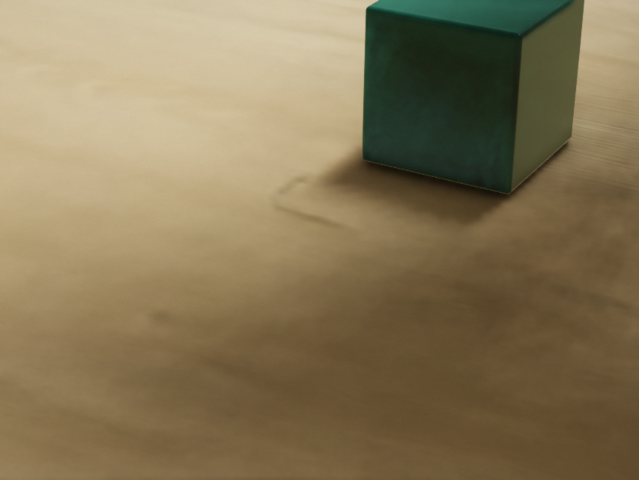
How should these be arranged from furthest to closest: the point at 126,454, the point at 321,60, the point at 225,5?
the point at 225,5, the point at 321,60, the point at 126,454

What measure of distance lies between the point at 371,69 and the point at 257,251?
0.075 metres

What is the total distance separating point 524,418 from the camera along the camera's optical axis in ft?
1.245

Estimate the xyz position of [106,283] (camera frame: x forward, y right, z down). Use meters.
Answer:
(0.437, -0.057, 0.012)

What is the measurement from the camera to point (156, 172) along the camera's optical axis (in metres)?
0.502

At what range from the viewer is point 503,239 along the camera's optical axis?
1.518ft

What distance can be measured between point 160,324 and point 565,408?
4.13 inches

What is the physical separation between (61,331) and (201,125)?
13.9 cm

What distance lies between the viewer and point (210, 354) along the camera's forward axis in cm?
40.4

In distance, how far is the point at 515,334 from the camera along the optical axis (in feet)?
1.359

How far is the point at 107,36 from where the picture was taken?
613 millimetres

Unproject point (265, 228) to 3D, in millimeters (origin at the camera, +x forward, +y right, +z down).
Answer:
(468, -15, -3)

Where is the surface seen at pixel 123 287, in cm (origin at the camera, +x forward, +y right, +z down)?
(43.5, -5.2, 1.3)

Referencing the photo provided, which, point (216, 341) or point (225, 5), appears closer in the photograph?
point (216, 341)

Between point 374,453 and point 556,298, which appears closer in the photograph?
point 374,453

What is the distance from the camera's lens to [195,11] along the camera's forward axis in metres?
0.640

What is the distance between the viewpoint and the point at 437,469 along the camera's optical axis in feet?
1.182

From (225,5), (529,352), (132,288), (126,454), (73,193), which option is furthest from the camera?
(225,5)

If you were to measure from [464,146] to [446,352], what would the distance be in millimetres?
100

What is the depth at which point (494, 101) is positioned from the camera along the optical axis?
18.79 inches

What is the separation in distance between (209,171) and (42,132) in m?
0.063

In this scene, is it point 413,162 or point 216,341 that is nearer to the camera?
point 216,341

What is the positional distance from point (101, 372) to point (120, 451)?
0.035m
